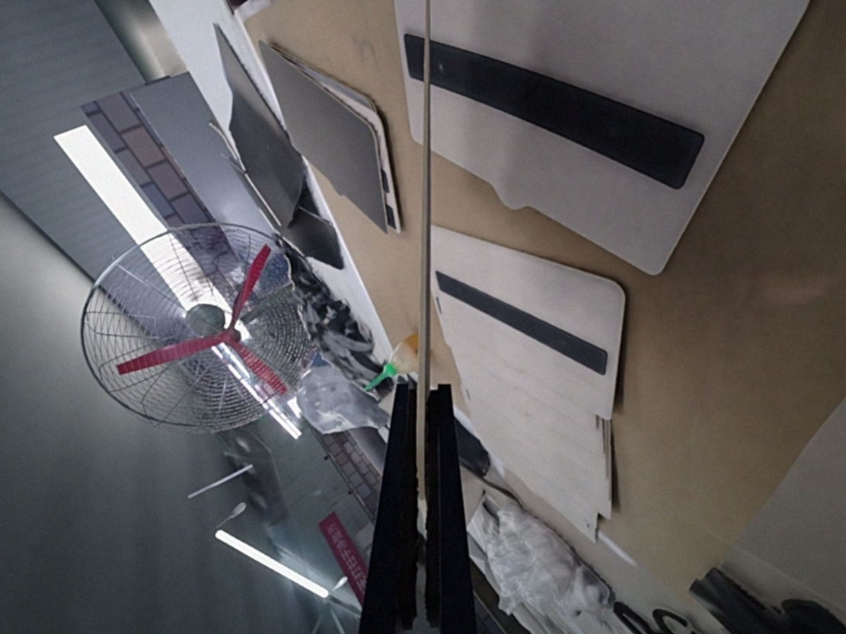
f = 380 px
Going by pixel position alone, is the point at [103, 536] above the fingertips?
No.
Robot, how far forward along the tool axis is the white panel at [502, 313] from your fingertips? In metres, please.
Depth-wise, along the approach, the white panel at [502, 313] lies in front of the fingers by 0.275 m.
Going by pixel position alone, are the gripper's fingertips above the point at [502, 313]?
No.
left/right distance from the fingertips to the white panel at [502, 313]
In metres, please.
The sideways correction needed to align the end effector with the white panel at [502, 313] is 0.083 m to the right.
